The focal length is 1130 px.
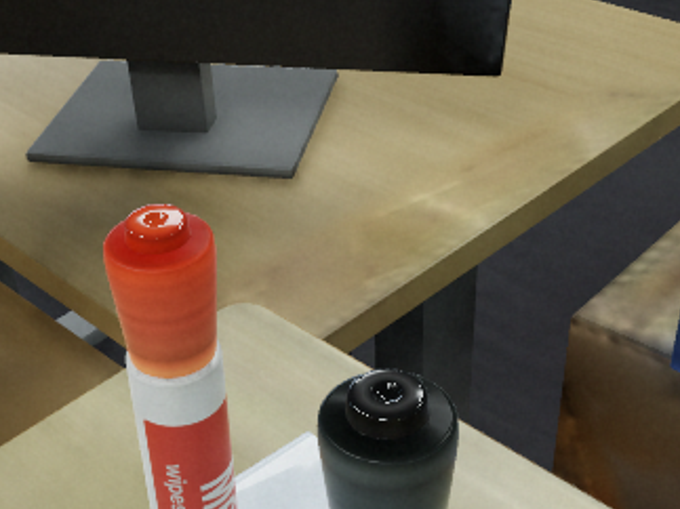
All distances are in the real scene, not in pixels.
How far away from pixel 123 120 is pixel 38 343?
9.47 inches

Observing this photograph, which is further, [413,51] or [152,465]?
[413,51]

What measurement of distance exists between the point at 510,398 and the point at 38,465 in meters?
1.301

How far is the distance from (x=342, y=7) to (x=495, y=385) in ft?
3.598

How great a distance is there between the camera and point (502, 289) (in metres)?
1.991

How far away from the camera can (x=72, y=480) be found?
522 mm

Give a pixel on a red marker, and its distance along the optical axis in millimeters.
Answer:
(182,421), 198 millimeters

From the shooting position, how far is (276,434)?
0.545 metres

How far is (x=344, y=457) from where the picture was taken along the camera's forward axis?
0.473ft

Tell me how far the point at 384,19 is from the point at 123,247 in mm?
624

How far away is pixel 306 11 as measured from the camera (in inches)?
31.09

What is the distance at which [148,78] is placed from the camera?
2.871 feet

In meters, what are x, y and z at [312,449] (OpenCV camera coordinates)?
(-0.007, 0.053, 0.307)

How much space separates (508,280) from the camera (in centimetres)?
201.1

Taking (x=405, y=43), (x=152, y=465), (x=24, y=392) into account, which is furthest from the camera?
(x=405, y=43)

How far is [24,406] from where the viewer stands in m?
0.696

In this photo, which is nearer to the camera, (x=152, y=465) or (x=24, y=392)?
(x=152, y=465)

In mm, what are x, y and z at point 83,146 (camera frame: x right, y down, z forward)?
(-203, -86, 886)
